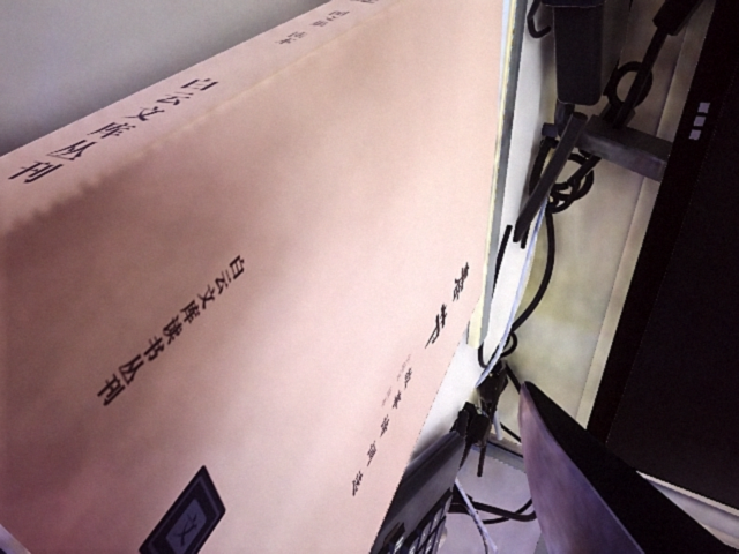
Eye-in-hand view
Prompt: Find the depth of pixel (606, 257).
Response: 44.6 cm.

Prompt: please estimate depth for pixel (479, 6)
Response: 17.2 cm.

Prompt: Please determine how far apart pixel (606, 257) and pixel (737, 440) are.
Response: 16.4 cm.

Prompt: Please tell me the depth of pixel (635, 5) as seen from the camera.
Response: 33.6 cm.

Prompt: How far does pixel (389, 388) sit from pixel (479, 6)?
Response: 12.8 cm.

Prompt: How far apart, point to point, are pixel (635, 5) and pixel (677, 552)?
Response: 36.4 cm.

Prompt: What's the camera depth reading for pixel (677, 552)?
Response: 6.8 cm.

